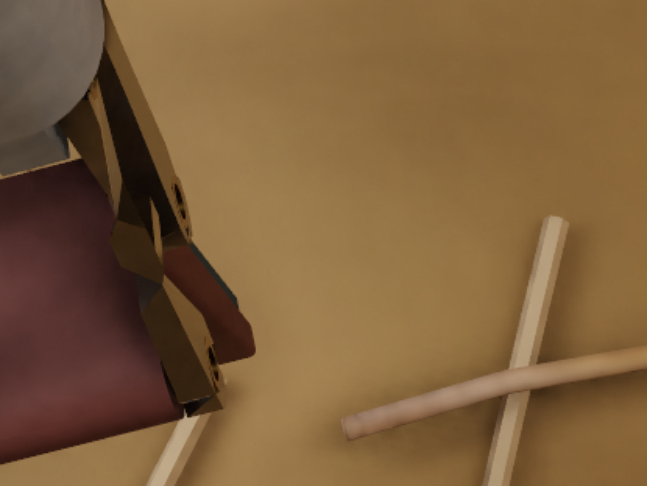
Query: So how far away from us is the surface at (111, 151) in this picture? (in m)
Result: 0.429 m.
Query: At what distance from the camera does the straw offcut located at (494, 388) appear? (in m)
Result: 0.552 m.
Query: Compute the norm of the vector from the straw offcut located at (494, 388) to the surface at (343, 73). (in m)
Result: 0.050 m.
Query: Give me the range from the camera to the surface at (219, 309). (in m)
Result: 0.499 m.
